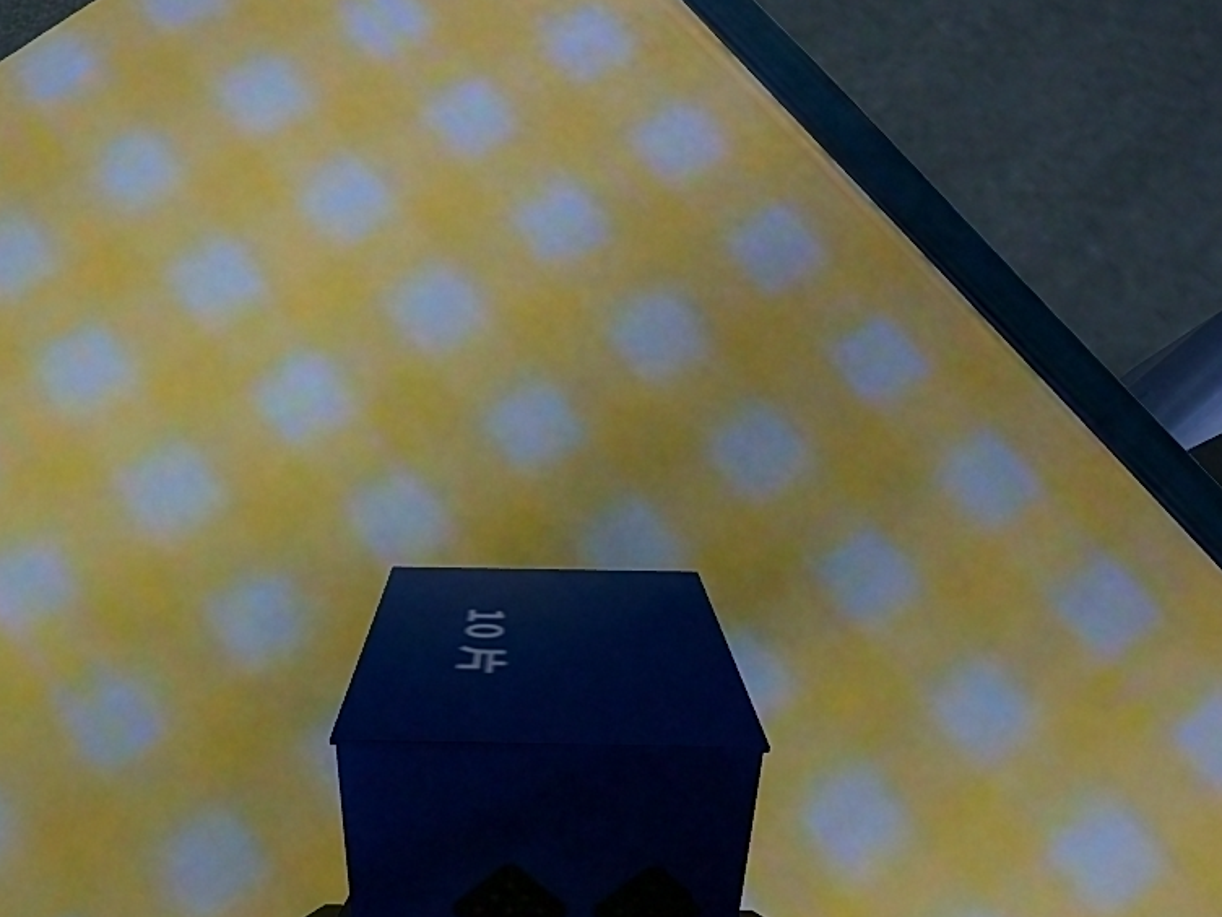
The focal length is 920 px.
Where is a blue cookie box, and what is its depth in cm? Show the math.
Location: (525, 821)
Edge pixels: (347, 870), (744, 877)
Apparent span = √((744 - 347)² + (877 - 870)²) = 397 px
Actual span ≈ 4.4 cm
Depth = focal length × actual span / apparent span = 920 × 4.4 / 397 = 10.2 cm
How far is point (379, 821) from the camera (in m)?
0.10
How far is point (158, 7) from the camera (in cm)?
36.0
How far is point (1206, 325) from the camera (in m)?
0.85
